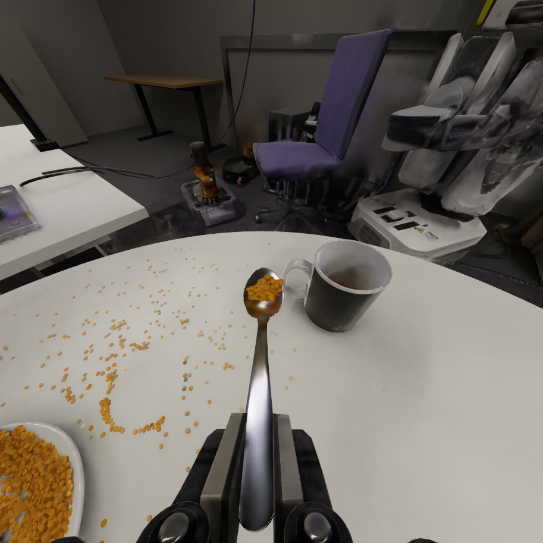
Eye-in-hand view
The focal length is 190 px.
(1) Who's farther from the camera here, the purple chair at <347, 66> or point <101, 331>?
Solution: Probably the purple chair at <347, 66>.
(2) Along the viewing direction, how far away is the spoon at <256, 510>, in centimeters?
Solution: 5.1 cm, roughly.
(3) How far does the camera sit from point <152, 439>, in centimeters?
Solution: I'd say 18.8 cm.
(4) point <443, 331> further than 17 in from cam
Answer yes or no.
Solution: No.
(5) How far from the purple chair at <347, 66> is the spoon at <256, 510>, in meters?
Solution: They're about 1.612 m apart.
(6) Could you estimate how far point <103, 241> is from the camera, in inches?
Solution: Point <103, 241> sits about 50.4 in away.
